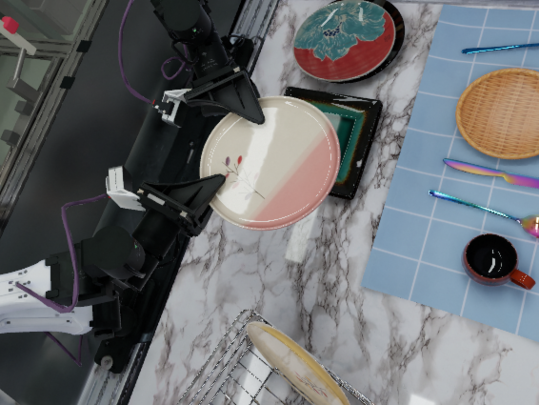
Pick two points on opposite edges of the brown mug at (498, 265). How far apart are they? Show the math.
Physical size ≈ 8.1 cm
Edges: (496, 286), (501, 236)
Apparent size = sqrt((501 - 496)^2 + (286 - 236)^2) = 50 px
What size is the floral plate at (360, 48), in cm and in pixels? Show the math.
Physical size ≈ 21.7 cm
Edges: (293, 40), (395, 40)
Apparent size = 395 - 293 = 102 px
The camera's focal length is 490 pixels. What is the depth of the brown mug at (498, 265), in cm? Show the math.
Distance from the camera = focal length * physical size / apparent size = 490 * 8.1 / 50 = 79.4 cm
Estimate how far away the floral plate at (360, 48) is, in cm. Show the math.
Distance from the camera = focal length * physical size / apparent size = 490 * 21.7 / 102 = 104.2 cm
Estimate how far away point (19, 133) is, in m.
1.386
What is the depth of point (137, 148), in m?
1.209
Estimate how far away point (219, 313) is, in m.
0.977
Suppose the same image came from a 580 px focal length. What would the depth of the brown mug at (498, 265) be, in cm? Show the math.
Distance from the camera = focal length * physical size / apparent size = 580 * 8.1 / 50 = 94.0 cm
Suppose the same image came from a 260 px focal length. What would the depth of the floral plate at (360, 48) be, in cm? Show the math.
Distance from the camera = focal length * physical size / apparent size = 260 * 21.7 / 102 = 55.3 cm
